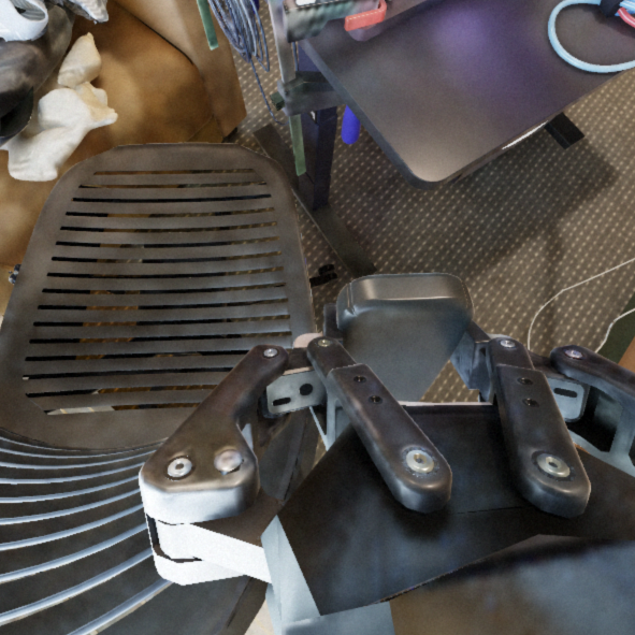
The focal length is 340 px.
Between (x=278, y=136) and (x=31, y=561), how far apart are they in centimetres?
102.9

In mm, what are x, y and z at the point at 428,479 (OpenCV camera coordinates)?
(20, 28, 68)

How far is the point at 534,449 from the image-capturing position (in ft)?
0.242

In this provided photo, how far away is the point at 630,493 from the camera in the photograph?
0.073 meters

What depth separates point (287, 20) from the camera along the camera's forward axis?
0.869 ft

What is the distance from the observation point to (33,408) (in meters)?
0.522

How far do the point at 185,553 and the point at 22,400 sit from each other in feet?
1.962

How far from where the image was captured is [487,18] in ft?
1.010

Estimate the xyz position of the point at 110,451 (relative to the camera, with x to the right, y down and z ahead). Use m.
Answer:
(-0.201, 0.120, 0.353)

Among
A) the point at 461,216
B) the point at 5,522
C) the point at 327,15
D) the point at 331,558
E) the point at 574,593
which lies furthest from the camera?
the point at 461,216

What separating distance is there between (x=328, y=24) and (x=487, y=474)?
398 mm

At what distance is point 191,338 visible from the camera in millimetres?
578

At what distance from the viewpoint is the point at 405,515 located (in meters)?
0.069

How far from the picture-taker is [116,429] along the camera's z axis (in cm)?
53.7

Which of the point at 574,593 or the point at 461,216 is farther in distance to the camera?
the point at 461,216

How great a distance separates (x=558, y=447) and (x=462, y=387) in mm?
980

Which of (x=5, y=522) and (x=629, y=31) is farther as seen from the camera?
(x=629, y=31)
